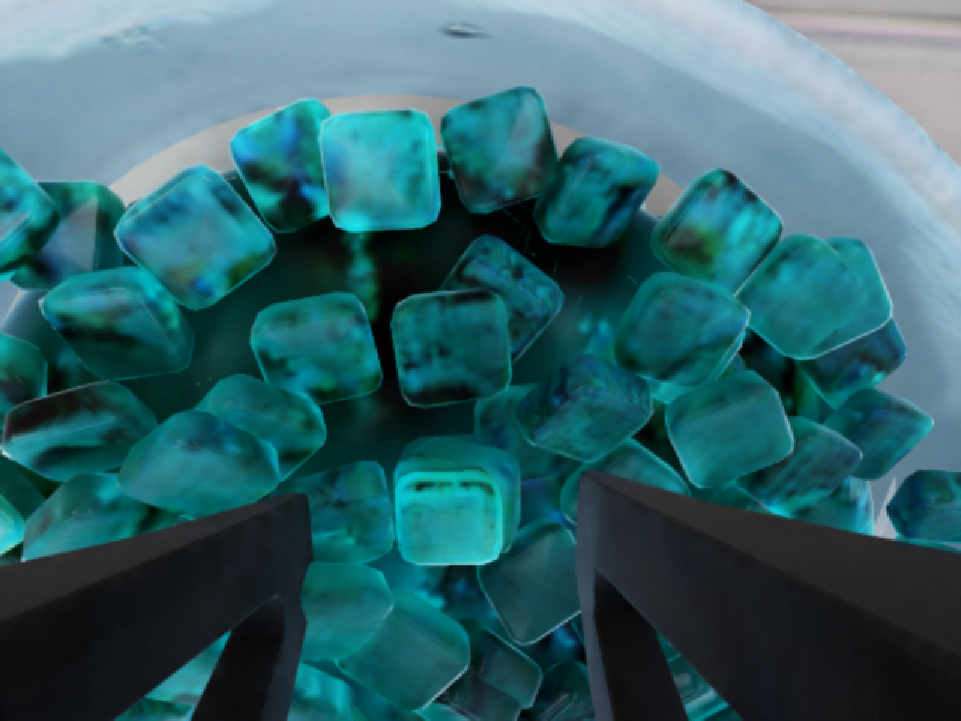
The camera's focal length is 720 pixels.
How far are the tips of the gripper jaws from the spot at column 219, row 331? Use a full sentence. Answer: The gap between the jaw tips and the spot at column 219, row 331 is about 45mm.
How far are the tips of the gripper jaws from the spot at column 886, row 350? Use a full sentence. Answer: The gap between the jaw tips and the spot at column 886, row 350 is about 81mm.
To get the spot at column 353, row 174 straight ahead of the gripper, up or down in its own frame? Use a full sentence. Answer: In the gripper's own frame, the vertical direction toward the spot at column 353, row 174 is up.
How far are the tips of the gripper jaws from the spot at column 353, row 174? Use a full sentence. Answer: The gap between the jaw tips and the spot at column 353, row 174 is about 50mm.
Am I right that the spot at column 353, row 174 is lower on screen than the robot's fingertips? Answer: No.
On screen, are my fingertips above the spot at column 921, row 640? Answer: Yes.
